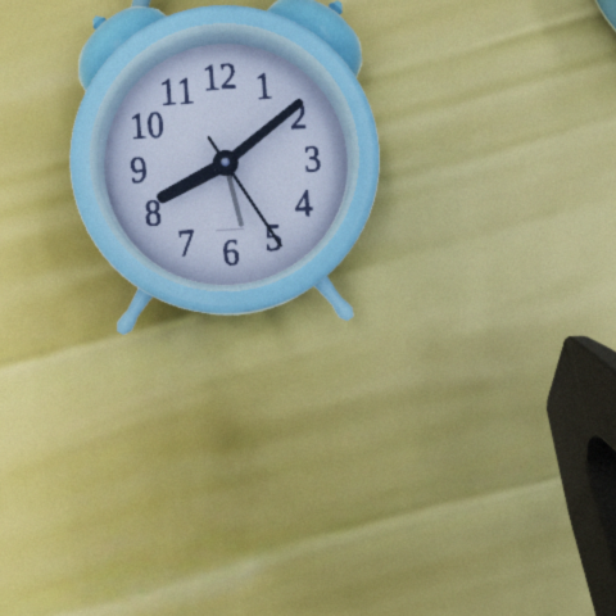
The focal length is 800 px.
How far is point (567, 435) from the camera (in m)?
0.11
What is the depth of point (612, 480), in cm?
10.6
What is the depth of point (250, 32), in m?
0.22
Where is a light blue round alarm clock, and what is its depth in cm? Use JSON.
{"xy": [170, 180], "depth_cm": 22.2}
